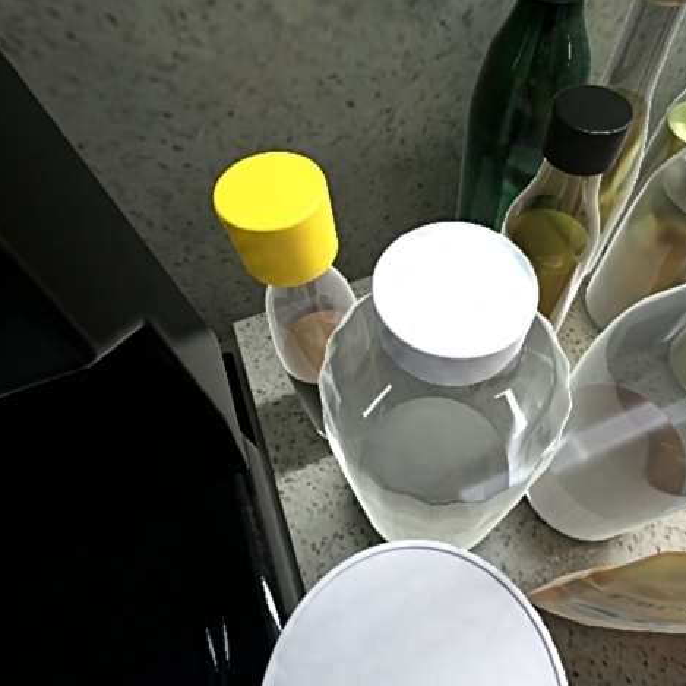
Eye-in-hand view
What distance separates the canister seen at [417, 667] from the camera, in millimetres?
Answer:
Approximately 136 mm
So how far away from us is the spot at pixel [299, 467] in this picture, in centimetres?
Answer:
Approximately 31.2 cm
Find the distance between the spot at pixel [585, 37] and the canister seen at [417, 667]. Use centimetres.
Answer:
Approximately 24.7 cm
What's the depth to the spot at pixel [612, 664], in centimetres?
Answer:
Approximately 23.4 cm
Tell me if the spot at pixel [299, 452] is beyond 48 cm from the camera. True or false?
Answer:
False
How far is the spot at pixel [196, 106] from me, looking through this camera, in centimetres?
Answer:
Approximately 22.9 cm
